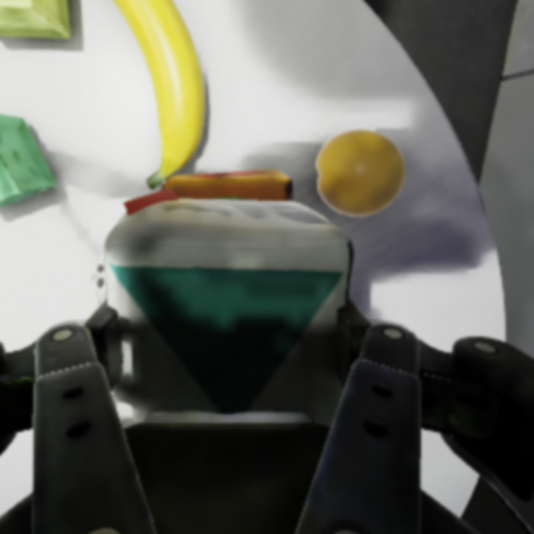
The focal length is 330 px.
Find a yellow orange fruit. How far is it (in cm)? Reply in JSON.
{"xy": [358, 187], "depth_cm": 21.5}
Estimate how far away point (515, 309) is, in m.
0.889
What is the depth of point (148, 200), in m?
0.122
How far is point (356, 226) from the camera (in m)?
0.276
